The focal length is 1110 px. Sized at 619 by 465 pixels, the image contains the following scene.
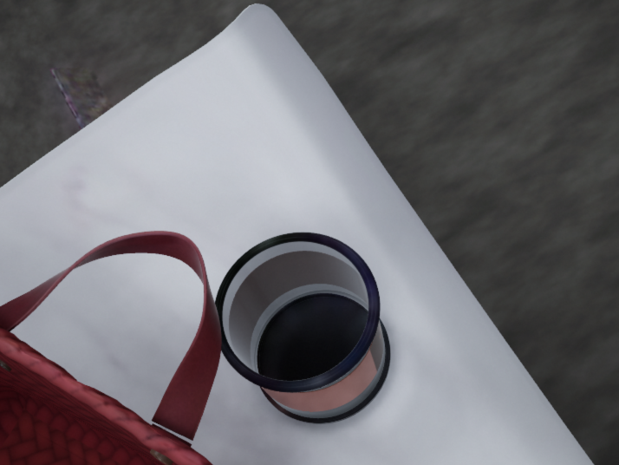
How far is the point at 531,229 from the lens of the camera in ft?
4.809

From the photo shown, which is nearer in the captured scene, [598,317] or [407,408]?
[407,408]

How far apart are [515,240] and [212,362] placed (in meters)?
0.965

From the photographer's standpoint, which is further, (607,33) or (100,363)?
(607,33)

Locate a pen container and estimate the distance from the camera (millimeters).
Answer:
(334,359), 692 millimeters

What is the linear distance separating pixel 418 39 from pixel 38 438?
103.7 cm

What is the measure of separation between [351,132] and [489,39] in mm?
856

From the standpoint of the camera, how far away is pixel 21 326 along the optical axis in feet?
2.429

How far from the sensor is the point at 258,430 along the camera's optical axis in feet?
2.252

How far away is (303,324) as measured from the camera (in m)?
0.704

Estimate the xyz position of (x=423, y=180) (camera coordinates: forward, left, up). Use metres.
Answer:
(1.518, -0.155, 0.071)

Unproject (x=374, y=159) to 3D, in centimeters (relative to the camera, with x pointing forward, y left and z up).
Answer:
(77.4, -4.5, 5.1)

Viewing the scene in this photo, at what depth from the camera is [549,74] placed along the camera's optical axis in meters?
1.545

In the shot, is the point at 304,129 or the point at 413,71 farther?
the point at 413,71

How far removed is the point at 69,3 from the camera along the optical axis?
68.17 inches

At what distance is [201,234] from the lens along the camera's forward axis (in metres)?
0.743

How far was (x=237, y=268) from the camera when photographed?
62.0cm

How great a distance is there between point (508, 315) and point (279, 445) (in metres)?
0.796
